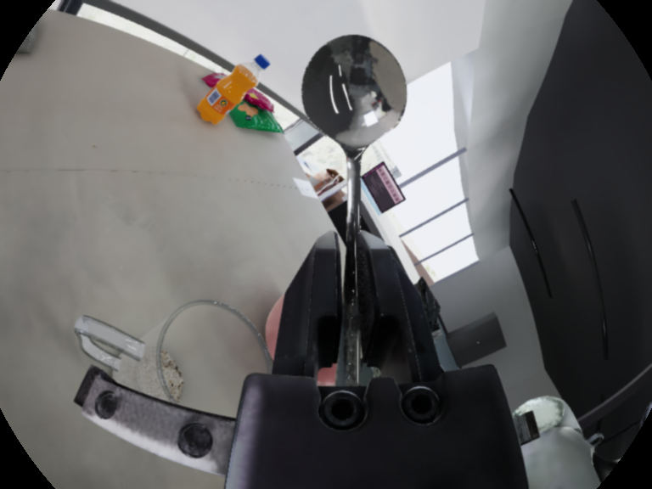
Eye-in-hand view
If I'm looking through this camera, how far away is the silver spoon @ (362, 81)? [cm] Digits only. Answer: 9.1
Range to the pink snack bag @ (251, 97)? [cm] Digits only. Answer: 53.4
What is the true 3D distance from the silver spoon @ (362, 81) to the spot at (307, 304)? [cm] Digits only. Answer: 9.1
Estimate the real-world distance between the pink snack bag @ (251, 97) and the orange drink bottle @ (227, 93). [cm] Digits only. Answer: 20.6
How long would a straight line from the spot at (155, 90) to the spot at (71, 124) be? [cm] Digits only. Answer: 19.3
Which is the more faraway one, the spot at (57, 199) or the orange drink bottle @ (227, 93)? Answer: orange drink bottle @ (227, 93)
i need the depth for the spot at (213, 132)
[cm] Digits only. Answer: 40.4
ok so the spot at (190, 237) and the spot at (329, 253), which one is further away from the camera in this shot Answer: spot at (190, 237)
